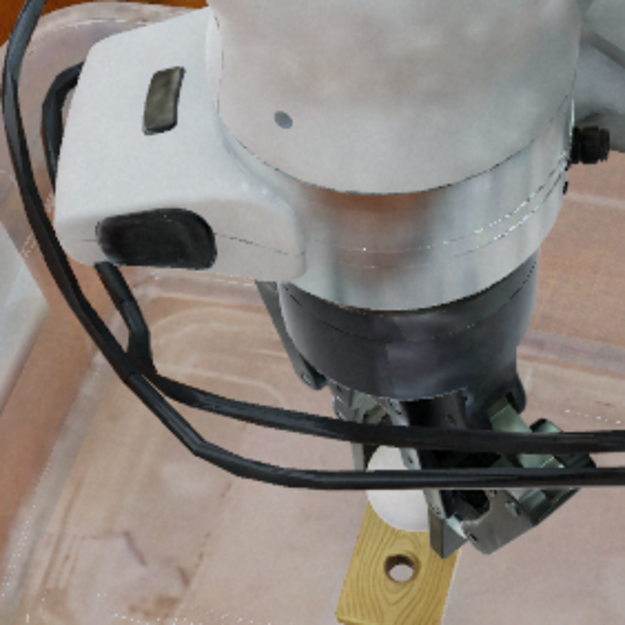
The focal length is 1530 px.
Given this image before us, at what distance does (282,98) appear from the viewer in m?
0.34

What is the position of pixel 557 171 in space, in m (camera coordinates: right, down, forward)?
(0.059, -0.034, 0.378)

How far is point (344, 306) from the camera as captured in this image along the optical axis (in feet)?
1.31

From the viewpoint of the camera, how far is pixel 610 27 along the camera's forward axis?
42.7 cm

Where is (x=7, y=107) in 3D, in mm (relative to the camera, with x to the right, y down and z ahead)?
(-87, -58, 438)

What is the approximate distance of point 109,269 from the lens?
0.39 metres

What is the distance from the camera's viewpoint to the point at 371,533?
1.939 ft

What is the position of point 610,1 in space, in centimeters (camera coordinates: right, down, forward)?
(8.3, -8.7, 43.8)

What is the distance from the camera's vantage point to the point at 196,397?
39.4cm

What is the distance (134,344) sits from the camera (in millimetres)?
386

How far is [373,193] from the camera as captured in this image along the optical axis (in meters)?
0.35

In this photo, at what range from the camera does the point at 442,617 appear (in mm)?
572
